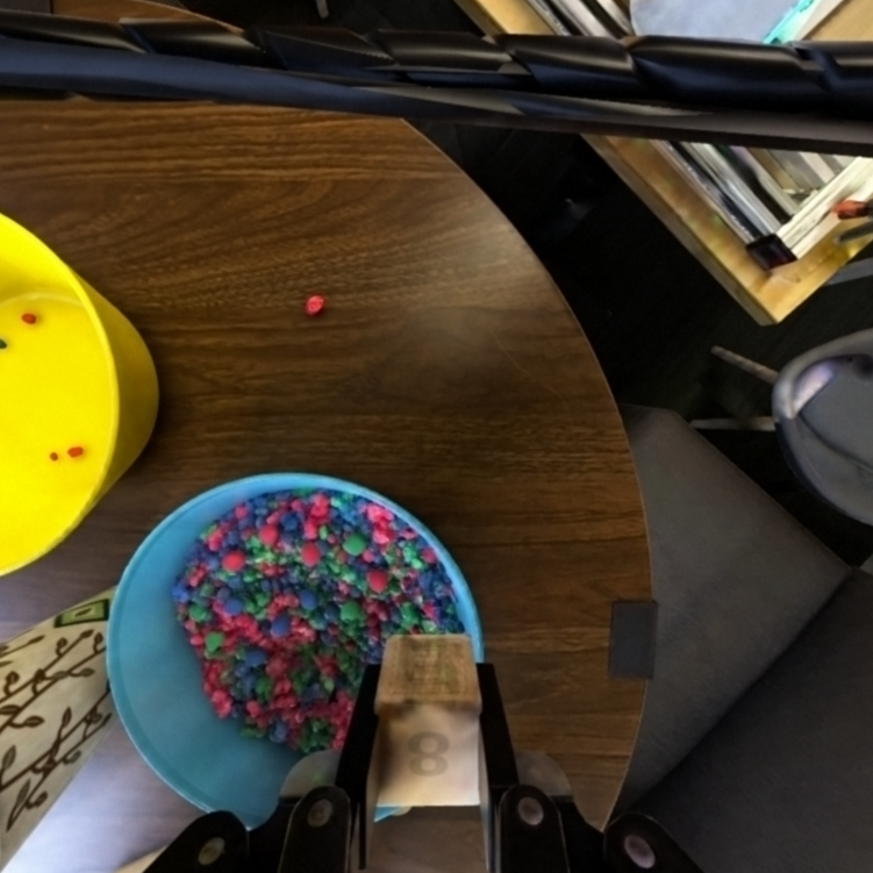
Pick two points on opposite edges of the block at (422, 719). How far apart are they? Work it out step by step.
Physical size ~ 2.6 cm
Endpoints: (379, 720), (478, 719)
Apparent size = sqrt((478 - 379)**2 + (720 - 719)**2) = 99 px
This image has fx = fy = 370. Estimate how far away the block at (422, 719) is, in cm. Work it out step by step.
Distance from the camera = focal length * physical size / apparent size = 370 * 2.6 / 99 = 9.7 cm
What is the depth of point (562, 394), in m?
0.227
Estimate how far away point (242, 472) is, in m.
0.234
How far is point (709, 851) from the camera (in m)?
0.793
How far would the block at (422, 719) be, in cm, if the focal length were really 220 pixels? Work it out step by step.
Distance from the camera = focal length * physical size / apparent size = 220 * 2.6 / 99 = 5.8 cm
